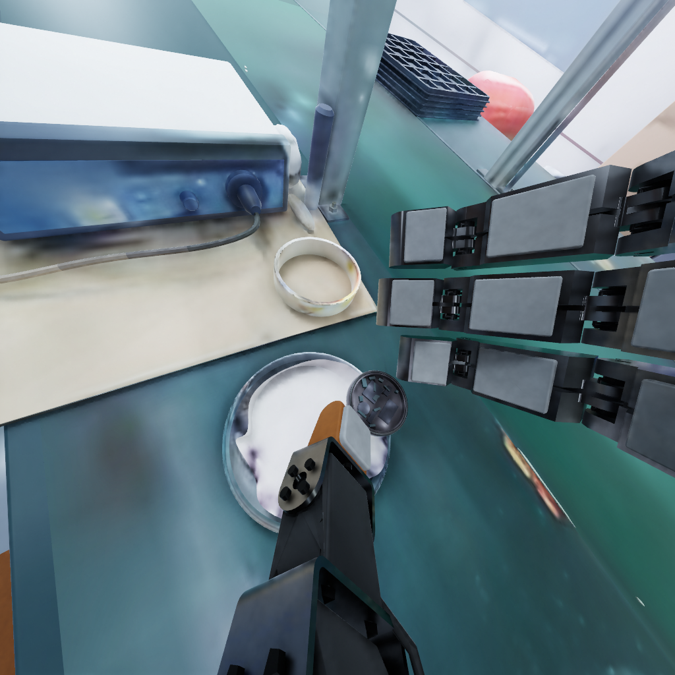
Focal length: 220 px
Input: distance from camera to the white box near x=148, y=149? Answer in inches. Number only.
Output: 6.5
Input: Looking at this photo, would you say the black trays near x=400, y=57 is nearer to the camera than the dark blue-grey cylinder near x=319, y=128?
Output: Nope
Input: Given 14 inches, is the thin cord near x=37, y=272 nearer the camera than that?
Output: Yep
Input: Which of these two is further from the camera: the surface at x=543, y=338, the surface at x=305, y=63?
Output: surface at x=305, y=63
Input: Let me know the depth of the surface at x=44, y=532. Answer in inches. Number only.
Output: 4.6
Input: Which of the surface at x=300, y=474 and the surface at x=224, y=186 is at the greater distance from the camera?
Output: surface at x=224, y=186
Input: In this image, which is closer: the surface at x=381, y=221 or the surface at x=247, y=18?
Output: surface at x=381, y=221
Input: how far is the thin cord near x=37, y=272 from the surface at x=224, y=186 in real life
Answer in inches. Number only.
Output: 6.0
